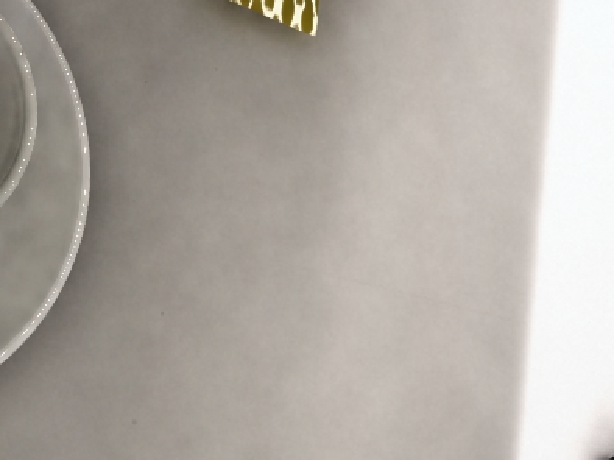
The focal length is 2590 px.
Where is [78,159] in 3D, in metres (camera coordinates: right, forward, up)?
(-0.052, 0.586, 0.016)

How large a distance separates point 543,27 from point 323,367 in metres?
0.115

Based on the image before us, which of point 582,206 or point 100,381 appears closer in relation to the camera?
point 100,381

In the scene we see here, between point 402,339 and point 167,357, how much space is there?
0.063 m

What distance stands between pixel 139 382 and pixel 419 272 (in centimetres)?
8.1

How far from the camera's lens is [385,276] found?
2.089 ft

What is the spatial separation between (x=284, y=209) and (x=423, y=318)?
0.044 meters

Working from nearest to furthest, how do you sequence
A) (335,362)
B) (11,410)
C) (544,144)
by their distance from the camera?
1. (11,410)
2. (335,362)
3. (544,144)

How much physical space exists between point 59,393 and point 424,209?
0.109 m

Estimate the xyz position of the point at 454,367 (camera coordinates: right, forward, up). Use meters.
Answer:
(0.036, 0.639, -0.034)

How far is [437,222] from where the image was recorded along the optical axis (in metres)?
0.647

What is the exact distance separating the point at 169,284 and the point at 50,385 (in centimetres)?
3.9

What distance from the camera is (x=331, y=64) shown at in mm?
644

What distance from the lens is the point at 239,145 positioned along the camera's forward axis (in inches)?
24.72

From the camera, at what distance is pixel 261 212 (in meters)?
0.626

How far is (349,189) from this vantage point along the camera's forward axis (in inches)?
25.13

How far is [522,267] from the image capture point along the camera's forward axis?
2.146ft

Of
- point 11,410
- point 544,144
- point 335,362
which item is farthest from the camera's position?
point 544,144

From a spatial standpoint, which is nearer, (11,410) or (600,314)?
(11,410)

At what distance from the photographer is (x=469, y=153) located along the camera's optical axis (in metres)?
0.655

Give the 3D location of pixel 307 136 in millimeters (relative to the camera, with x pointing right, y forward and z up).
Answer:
(0, 637, 23)

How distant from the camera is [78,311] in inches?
23.63

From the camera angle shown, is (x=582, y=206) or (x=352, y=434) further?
(x=582, y=206)
